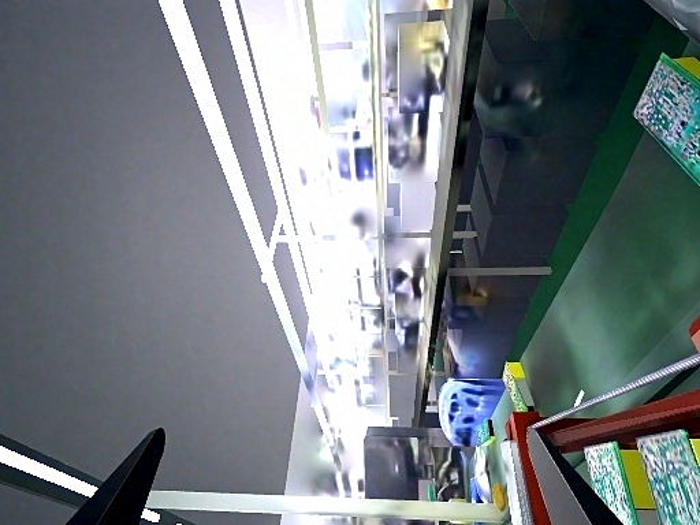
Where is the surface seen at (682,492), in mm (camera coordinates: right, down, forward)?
(249, 172, 298)

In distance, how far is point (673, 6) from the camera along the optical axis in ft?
1.15

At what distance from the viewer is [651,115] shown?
1.535ft

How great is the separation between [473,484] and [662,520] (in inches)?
53.52

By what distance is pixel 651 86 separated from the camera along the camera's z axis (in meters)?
0.46

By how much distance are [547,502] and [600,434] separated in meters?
0.41

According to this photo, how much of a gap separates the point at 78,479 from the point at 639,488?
135.2 cm

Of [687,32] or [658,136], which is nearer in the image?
[687,32]

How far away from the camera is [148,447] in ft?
0.30

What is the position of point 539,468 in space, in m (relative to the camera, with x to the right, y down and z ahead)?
(0.044, 0.048, 0.093)

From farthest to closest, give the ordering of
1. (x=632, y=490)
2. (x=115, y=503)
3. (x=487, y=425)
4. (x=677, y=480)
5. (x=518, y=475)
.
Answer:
(x=487, y=425), (x=518, y=475), (x=632, y=490), (x=677, y=480), (x=115, y=503)

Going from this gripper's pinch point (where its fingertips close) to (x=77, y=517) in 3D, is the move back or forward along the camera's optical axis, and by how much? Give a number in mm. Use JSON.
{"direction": "back", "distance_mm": 30}

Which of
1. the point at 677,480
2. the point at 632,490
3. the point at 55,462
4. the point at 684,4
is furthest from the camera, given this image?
the point at 55,462

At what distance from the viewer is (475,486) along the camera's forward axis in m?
1.50

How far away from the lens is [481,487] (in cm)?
138.7

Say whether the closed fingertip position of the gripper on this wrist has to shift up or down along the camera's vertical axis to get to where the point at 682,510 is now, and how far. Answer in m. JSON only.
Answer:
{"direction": "down", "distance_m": 0.147}

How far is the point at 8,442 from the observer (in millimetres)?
928

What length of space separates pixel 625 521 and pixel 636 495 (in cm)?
2.8

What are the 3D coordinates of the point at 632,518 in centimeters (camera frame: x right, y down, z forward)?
(25.6, 23.2, 36.1)

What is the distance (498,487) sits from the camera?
1235mm

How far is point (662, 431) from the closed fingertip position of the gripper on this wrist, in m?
0.35

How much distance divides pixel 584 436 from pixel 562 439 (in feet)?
0.19

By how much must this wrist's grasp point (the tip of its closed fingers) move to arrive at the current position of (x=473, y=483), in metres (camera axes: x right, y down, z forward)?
(0.468, 0.796, 1.402)

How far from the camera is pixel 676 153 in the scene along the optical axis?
0.44 m

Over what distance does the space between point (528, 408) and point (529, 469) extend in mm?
496

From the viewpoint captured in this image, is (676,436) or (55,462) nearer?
(676,436)

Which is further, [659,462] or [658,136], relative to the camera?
[658,136]
